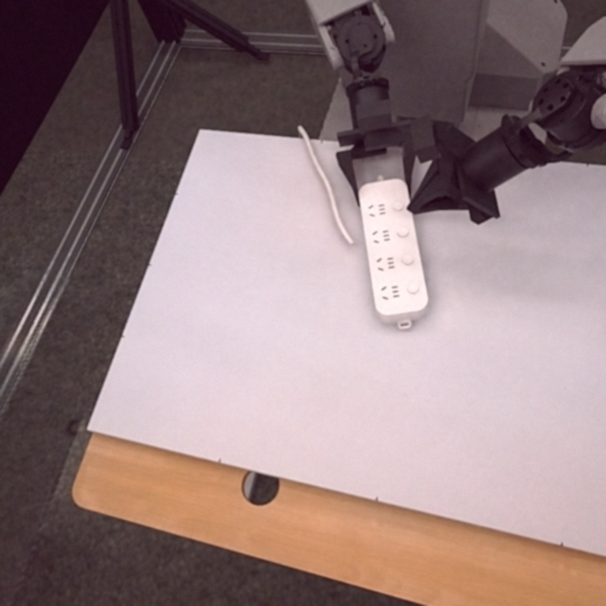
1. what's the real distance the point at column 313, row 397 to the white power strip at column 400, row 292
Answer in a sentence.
Taking depth into account, the point at column 313, row 397 and the white power strip at column 400, row 292 are 174 mm apart.
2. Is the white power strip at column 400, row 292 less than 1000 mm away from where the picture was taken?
yes
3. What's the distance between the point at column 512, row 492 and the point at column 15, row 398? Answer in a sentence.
A string stretched from the point at column 512, row 492 to the point at column 15, row 398 would measure 1327 mm.
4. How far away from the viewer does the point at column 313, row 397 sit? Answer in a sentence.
The point at column 313, row 397 has a depth from the camera of 783 mm.
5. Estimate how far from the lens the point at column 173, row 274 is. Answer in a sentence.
The point at column 173, row 274 lies at roughly 894 mm from the camera.
